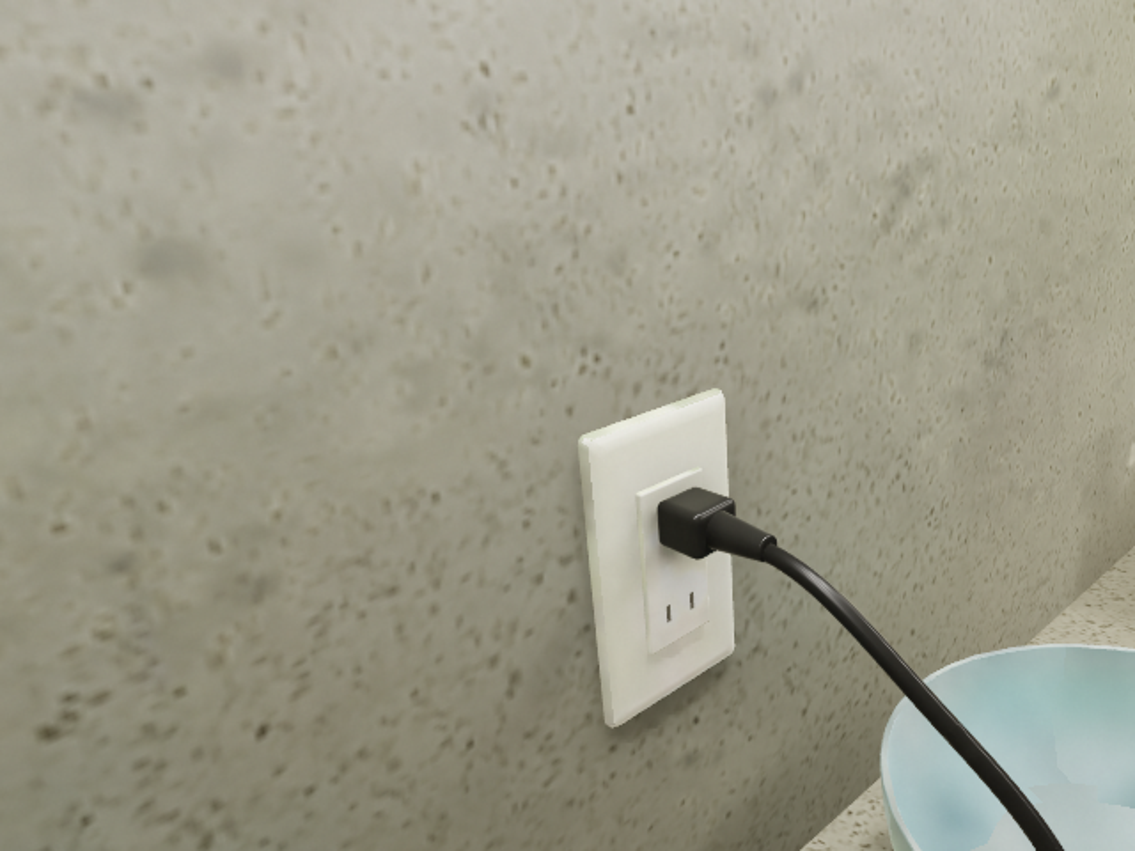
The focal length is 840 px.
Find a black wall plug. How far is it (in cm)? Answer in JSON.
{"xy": [717, 523], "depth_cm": 28.9}
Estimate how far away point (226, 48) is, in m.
0.195
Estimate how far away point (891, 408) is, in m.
0.411
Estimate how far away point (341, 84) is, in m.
0.213
